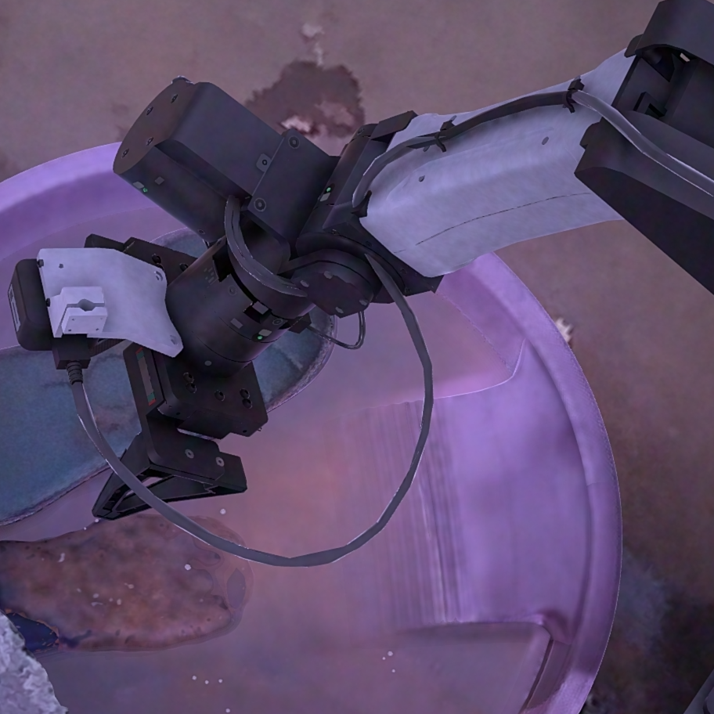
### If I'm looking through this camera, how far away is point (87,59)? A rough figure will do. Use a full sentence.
The picture puts point (87,59) at a depth of 2.0 m.

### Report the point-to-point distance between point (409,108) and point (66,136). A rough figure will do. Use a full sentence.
The distance from point (409,108) to point (66,136) is 0.2 m.

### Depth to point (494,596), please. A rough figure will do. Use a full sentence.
From the look of it, point (494,596) is 1.7 m from the camera.

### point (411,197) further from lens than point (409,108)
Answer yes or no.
No.

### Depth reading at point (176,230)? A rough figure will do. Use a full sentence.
Point (176,230) is at a depth of 1.8 m.

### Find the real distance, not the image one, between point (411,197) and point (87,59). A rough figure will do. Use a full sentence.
From point (411,197) to point (87,59) it is 0.7 m.

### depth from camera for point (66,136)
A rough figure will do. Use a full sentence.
The camera is separated from point (66,136) by 2.0 m.

